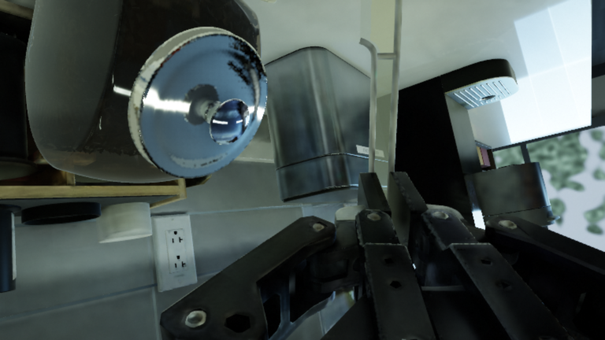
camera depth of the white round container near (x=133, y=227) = 0.48 metres
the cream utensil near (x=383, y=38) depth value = 0.16 metres
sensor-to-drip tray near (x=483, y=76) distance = 0.75 metres
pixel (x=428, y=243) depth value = 0.12 metres
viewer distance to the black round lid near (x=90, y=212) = 0.43 metres
